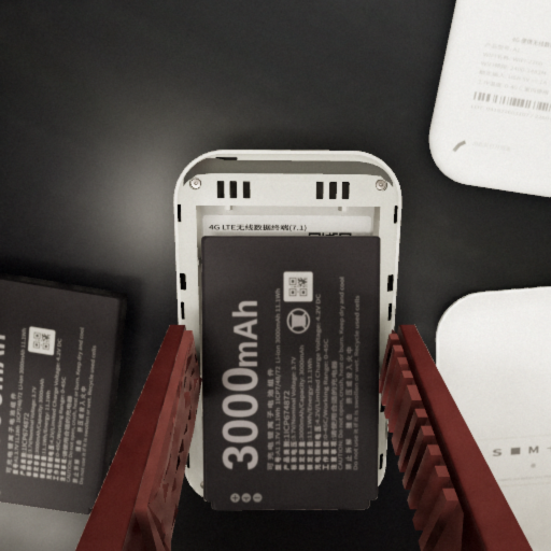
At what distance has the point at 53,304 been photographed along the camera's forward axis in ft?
0.386

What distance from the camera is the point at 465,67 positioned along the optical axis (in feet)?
0.356

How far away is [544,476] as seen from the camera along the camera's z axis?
0.443ft

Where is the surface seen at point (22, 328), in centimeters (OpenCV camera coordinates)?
(-7.6, 1.6, 11.9)

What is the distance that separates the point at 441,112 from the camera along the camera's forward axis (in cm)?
11.2

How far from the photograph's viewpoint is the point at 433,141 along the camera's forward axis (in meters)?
0.114

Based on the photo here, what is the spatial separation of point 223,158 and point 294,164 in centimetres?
2.0

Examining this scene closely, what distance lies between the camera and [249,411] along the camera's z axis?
0.107m

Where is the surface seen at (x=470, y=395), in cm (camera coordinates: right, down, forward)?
(6.4, 3.9, 13.0)

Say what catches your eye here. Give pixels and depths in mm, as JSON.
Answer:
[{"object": "black battery", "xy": [255, 431], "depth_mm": 107}]

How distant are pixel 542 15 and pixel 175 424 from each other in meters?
0.139

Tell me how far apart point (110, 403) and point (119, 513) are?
6.8 cm

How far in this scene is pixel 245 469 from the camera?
0.108 meters

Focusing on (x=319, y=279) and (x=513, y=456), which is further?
(x=513, y=456)

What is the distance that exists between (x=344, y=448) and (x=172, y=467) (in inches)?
1.96

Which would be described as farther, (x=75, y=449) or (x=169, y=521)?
(x=75, y=449)

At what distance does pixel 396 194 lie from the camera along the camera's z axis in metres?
0.107

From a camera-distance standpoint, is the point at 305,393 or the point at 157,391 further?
the point at 305,393
